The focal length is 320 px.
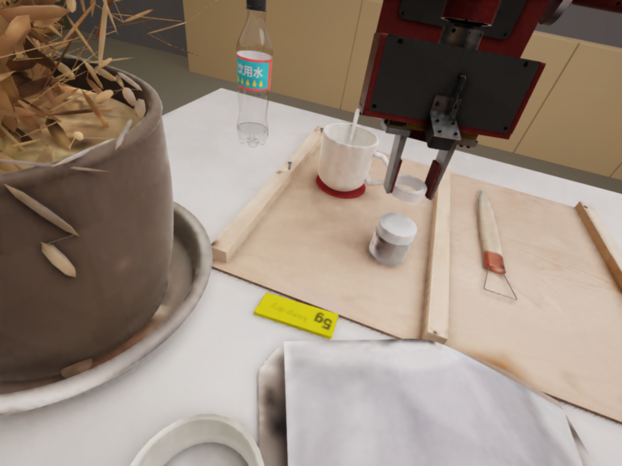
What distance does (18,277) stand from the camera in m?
0.175

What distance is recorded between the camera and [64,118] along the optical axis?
22.2cm

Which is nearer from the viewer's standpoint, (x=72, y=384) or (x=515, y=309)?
(x=72, y=384)

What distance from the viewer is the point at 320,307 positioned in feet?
1.166

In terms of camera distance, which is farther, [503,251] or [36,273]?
[503,251]

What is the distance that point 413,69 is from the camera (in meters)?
0.306

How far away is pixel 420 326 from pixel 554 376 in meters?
0.141

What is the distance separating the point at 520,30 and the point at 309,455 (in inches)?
31.69

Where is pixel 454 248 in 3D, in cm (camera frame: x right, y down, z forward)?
(21.2, 2.3, 47.2)

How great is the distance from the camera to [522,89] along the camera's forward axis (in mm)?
313

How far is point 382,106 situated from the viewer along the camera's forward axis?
324 mm

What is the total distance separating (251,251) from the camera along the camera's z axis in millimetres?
406

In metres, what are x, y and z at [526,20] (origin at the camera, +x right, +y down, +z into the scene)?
(0.418, -0.413, 0.621)

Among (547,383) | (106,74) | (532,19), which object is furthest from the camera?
(532,19)

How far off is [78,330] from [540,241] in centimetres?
61.4

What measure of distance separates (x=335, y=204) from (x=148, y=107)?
0.313m

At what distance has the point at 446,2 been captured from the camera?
295mm
